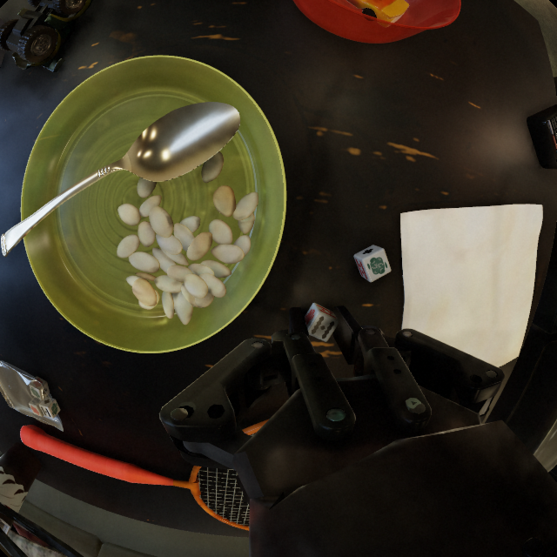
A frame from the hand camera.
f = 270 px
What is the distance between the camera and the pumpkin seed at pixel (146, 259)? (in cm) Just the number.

15.3

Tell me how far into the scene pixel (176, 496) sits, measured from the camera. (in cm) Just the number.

23.8

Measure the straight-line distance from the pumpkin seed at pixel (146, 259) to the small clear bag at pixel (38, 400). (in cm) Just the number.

20.3

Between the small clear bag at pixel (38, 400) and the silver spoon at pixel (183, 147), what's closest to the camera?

silver spoon

